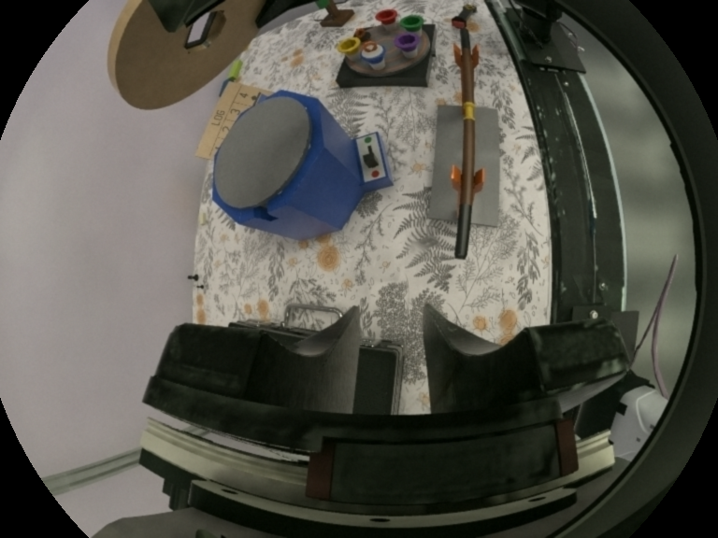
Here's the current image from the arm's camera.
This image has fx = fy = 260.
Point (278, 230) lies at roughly 354 millimeters from the camera.
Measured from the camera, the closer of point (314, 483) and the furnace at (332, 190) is point (314, 483).
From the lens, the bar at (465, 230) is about 217 millimeters away.
